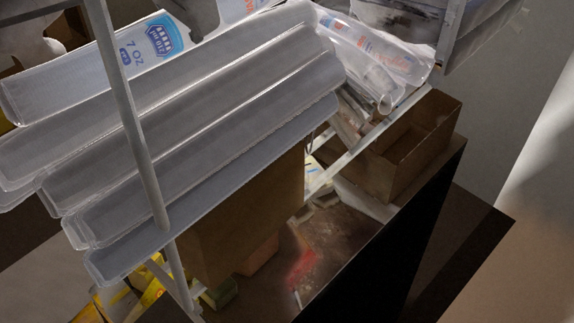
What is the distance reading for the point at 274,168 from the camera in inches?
42.72

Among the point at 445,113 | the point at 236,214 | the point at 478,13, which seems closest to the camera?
the point at 236,214

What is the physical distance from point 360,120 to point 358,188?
0.657 meters

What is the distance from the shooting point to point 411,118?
87.15 inches

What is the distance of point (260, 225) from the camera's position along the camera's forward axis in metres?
1.174

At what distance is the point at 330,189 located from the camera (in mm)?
2013

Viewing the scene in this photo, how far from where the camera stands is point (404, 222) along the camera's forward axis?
7.099ft

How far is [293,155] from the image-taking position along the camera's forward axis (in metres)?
1.121

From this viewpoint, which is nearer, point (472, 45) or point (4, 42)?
point (4, 42)

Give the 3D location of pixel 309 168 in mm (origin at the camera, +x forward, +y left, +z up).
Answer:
(2023, -85, -28)

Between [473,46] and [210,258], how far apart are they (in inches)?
41.62

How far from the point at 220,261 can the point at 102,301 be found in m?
0.667

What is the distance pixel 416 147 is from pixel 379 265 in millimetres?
615

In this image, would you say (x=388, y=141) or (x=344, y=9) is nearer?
(x=344, y=9)

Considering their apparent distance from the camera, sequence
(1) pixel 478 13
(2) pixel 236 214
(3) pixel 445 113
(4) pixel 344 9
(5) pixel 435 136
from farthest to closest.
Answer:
(3) pixel 445 113
(5) pixel 435 136
(4) pixel 344 9
(1) pixel 478 13
(2) pixel 236 214

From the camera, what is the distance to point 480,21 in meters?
1.558

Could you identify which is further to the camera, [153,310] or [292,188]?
[153,310]

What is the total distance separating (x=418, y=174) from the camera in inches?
82.59

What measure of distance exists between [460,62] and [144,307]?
1.204 m

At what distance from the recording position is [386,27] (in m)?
1.516

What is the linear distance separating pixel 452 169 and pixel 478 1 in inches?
38.30

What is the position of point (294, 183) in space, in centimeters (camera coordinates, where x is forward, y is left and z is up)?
(119.7, -1.7, -5.0)

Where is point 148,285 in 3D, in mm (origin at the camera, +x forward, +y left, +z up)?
(1676, 435, -390)
